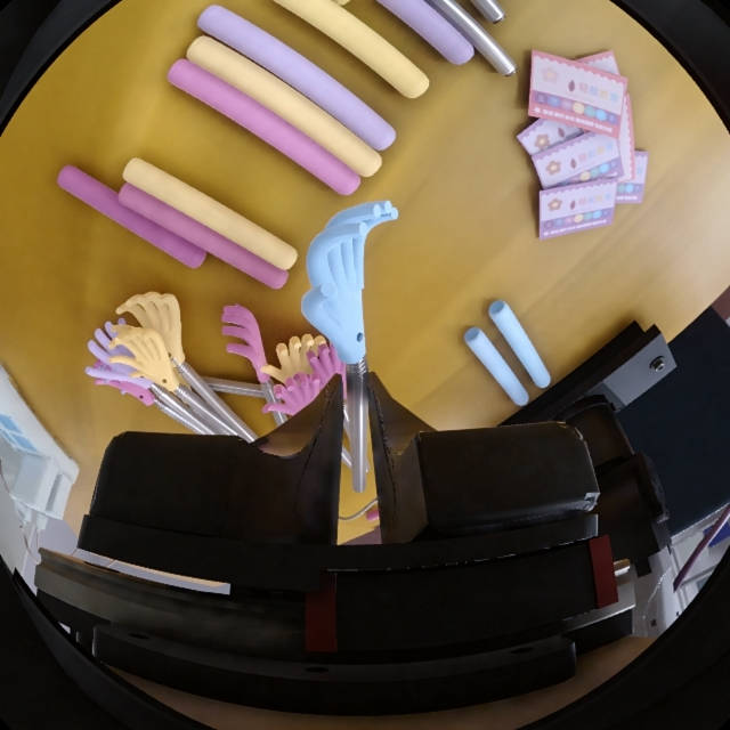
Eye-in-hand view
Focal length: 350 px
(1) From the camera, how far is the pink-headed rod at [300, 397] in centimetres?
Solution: I'd estimate 22.7cm.
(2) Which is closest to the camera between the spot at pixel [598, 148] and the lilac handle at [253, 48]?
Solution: Closer: the lilac handle at [253, 48]
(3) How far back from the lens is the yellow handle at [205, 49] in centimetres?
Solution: About 8.9cm.
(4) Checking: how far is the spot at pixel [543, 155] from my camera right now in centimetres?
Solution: 13.6cm, roughly.
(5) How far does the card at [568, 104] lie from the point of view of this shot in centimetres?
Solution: Close to 11.2cm.
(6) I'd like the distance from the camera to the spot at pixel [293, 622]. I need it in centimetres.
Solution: About 2.9cm.
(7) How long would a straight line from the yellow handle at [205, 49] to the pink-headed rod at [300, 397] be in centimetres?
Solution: Estimated: 20.3cm.
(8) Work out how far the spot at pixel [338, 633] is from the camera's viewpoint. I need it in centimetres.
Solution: 2.5cm or so.
